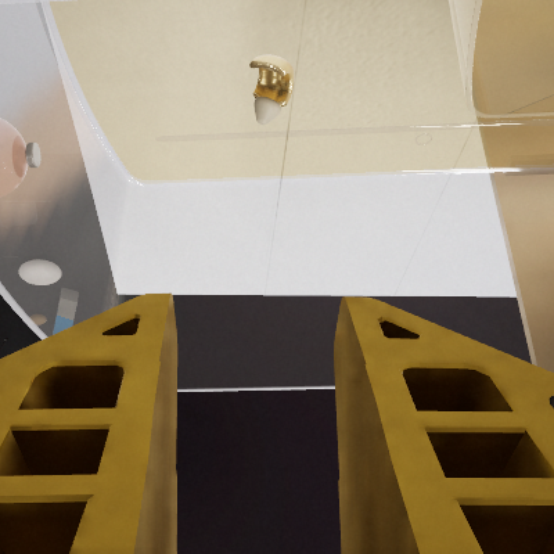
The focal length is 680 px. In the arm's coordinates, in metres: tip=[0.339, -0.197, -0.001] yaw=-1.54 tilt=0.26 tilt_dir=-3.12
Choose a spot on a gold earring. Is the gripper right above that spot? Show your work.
Gold earring: at (267, 99)
Where the gripper would land: (251, 2)
Offset right in the picture ≈ 0.004 m
Offset up in the picture ≈ -0.019 m
Picture right, in the arm's axes = (cos(yaw), sin(yaw)) = (cos(-1.54), sin(-1.54)) = (0.031, -1.000)
Picture up, in the arm's axes = (-sin(yaw), cos(yaw)) = (1.000, 0.031)
Move = offset right × picture right + offset up × picture up = 0.004 × (0.031, -1.000) + (-0.019) × (1.000, 0.031) = (-0.019, -0.005) m
Goal = tip + move = (0.339, -0.197) + (-0.019, -0.005) = (0.320, -0.202) m
Distance to move = √((-0.019)² + (-0.005)²) = 0.01965 m
Lined up (within 0.02 m)? 0.01965 < 0.02, so yes
